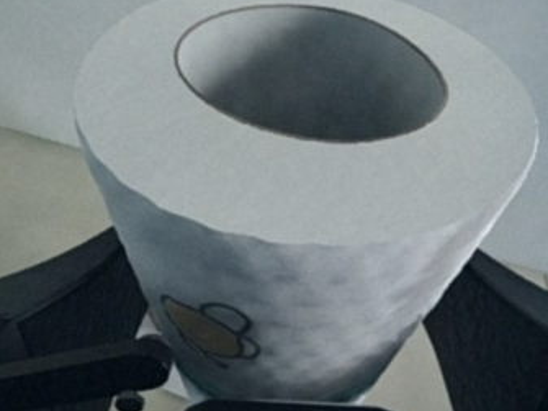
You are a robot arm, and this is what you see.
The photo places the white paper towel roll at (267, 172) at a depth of 4 cm.
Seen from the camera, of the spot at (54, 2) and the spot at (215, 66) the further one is the spot at (54, 2).
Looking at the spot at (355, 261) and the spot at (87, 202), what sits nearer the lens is the spot at (355, 261).
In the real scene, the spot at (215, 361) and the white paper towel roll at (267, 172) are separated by 4 cm, point to point.
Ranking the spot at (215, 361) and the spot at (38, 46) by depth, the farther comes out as the spot at (38, 46).
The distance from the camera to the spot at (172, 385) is 57 cm.
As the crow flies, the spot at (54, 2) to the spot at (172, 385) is 62 cm.
